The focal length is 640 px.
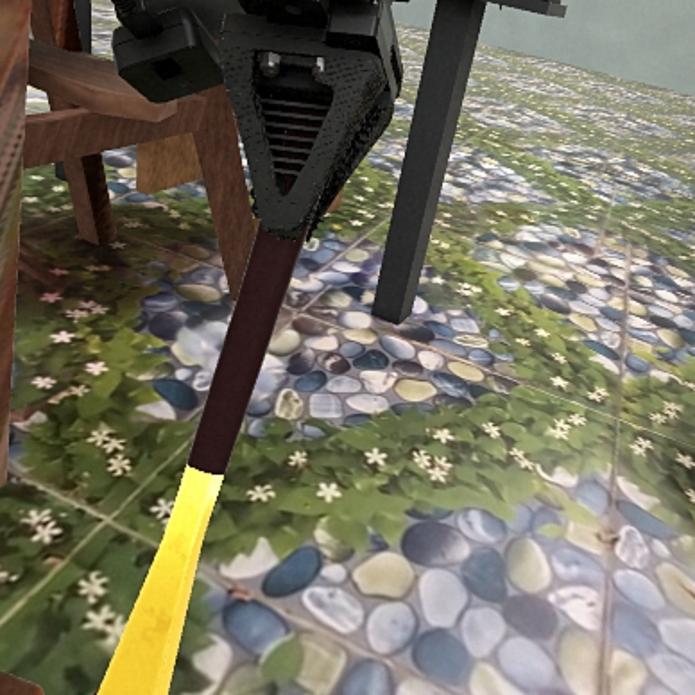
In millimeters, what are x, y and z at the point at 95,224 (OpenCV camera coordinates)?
(-344, -172, 888)

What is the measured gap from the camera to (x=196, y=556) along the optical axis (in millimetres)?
284

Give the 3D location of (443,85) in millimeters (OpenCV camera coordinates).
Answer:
(108, -296, 684)

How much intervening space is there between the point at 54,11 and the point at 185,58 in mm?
504

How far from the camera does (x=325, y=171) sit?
25.7 centimetres

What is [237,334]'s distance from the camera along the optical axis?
27.3cm

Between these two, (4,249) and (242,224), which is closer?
(4,249)

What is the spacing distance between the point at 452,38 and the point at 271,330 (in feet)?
1.724

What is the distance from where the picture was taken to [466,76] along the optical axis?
2.293ft

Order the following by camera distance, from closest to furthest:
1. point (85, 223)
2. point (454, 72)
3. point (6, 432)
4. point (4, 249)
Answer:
point (4, 249), point (6, 432), point (454, 72), point (85, 223)

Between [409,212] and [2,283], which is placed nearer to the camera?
[2,283]

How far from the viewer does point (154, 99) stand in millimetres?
313

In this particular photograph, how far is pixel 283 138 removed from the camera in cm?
26.1

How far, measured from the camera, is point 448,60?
26.36 inches

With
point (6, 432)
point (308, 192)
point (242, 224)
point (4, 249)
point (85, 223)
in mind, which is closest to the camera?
point (308, 192)

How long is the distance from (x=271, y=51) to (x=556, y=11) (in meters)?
0.494

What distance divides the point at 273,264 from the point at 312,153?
49 mm

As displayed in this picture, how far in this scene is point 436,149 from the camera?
0.720m

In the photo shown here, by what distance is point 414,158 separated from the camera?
2.422ft

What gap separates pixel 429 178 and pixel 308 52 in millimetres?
516

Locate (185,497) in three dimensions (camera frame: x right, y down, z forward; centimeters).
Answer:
(-6.7, 6.1, 27.8)

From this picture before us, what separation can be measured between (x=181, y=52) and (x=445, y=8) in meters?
0.474
